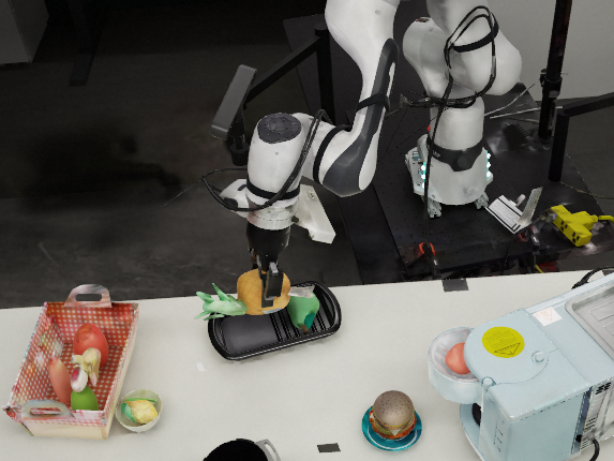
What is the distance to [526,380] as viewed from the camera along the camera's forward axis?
1251 mm

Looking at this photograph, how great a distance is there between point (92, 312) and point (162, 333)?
0.142 metres

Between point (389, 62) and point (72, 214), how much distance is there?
2111 mm

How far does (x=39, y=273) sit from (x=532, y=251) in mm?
1832

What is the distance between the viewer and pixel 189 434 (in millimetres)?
1477

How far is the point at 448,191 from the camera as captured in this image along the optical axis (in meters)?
1.836

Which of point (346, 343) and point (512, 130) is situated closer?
point (346, 343)

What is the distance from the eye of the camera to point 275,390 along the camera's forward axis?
60.34 inches

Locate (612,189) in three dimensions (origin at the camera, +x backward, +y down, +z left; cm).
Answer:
(-303.0, -14.9, -110.2)

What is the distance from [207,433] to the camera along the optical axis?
58.08 inches

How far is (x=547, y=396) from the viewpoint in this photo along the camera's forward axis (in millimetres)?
1226

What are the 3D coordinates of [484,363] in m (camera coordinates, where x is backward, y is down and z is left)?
(-1.280, 0.204, -0.272)

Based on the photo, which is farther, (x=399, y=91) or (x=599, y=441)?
(x=399, y=91)

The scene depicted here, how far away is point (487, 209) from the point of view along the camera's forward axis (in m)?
1.857

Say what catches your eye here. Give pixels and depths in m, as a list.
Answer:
- light blue machine [528, 410]: 1.211 m
- yellow toy [141, 409]: 1.463 m
- orange pineapple plush [244, 286]: 1.483 m

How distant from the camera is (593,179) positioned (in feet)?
10.099

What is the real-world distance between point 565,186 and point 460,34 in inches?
23.08
